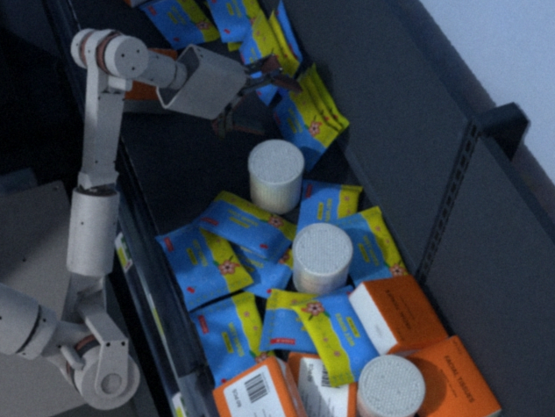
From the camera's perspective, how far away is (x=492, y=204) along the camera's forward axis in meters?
0.817

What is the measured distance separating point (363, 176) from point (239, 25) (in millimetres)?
354

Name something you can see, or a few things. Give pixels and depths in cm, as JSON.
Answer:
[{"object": "orange tissue pack", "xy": [473, 399], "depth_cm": 95.1}, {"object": "white swab tub", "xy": [402, 388], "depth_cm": 91.6}]

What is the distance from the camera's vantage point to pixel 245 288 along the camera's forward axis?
1.060 metres

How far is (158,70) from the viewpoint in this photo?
974 millimetres

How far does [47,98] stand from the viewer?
2245 mm

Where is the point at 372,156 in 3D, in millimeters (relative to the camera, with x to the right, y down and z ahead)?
(131, -71, 1099)

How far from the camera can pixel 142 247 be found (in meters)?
1.137

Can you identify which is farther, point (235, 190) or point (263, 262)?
point (235, 190)

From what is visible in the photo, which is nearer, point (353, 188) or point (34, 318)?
point (34, 318)

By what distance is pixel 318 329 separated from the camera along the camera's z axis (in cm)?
98.6

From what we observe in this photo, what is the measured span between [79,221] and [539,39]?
53.5cm

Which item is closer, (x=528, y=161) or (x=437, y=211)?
(x=528, y=161)

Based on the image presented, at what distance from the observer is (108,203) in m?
0.921

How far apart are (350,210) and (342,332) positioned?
209 millimetres

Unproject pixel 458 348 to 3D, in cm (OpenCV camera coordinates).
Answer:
(22.6, 17.5, 99.1)

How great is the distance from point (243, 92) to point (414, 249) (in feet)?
1.014

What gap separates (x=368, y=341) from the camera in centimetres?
98.6
